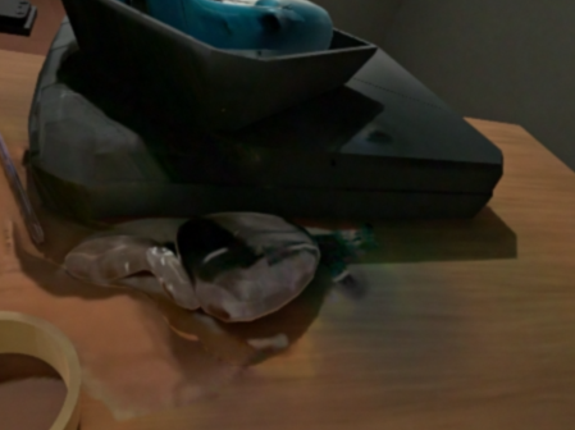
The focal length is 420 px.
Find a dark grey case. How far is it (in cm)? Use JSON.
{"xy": [351, 129], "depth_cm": 41.4}
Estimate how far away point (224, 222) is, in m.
0.324
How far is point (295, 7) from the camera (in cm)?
44.1
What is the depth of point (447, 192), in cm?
43.2
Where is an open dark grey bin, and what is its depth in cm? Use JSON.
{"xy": [250, 87], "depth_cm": 31.6}
